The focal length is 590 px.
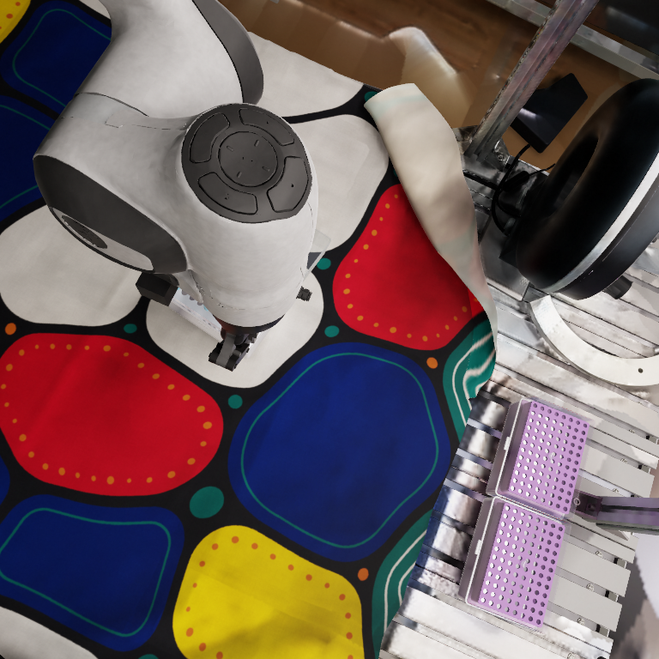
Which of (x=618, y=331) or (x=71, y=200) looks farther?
(x=618, y=331)

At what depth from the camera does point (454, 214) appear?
762 millimetres

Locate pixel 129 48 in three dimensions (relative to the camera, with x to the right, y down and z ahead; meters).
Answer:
(-0.122, -0.172, 0.361)

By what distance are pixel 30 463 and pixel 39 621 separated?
0.530ft

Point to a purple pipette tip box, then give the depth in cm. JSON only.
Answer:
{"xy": [514, 531], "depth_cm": 63.9}

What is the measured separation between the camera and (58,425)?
0.66m

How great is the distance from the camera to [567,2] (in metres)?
0.56

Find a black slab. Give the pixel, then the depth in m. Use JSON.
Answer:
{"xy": [544, 109], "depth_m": 1.715}

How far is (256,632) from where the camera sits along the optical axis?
0.63 metres

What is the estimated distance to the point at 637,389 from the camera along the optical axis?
76.8 cm

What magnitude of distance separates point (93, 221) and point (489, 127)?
1.879ft

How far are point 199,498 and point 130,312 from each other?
0.23 metres

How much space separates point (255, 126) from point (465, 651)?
617 millimetres

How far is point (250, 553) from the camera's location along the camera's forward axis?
25.74 inches

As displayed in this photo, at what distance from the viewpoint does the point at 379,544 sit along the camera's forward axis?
26.53 inches

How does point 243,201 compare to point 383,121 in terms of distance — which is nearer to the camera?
point 243,201

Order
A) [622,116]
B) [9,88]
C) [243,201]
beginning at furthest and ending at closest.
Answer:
[9,88] > [622,116] > [243,201]

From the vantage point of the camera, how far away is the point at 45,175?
34.7 centimetres

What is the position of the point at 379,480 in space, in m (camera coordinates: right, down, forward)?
(0.059, 0.178, 0.693)
